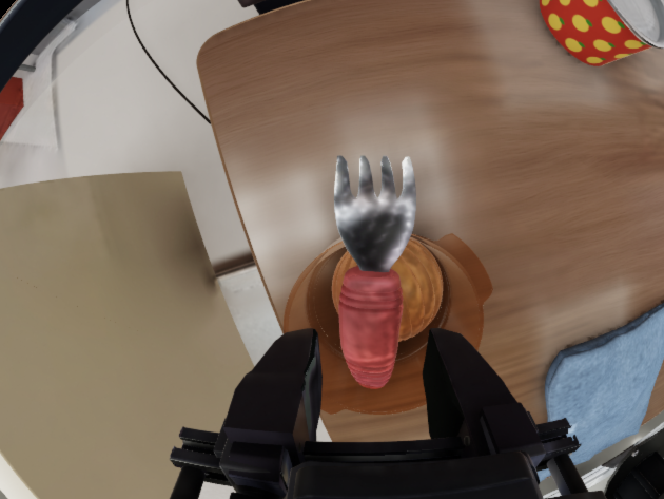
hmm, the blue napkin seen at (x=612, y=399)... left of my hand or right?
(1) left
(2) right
(2) right
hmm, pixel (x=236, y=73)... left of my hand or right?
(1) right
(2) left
(2) left
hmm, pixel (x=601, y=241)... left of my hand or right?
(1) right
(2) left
(1) right
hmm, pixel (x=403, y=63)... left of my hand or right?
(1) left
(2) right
(2) right
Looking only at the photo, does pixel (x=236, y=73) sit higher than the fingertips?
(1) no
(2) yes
(2) yes
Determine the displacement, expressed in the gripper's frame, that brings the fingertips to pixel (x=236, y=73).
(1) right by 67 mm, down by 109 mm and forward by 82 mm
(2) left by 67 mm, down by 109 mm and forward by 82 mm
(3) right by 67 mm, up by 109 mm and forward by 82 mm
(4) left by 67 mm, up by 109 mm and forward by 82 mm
(4) left by 67 mm, up by 109 mm and forward by 82 mm
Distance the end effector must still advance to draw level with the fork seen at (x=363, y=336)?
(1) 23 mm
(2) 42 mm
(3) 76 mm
(1) 23 mm
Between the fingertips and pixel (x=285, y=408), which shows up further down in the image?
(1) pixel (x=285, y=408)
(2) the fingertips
(1) pixel (x=285, y=408)
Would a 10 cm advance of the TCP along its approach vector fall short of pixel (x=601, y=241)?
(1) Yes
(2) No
(2) No
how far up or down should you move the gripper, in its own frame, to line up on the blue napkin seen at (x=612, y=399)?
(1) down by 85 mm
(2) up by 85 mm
(1) down by 85 mm
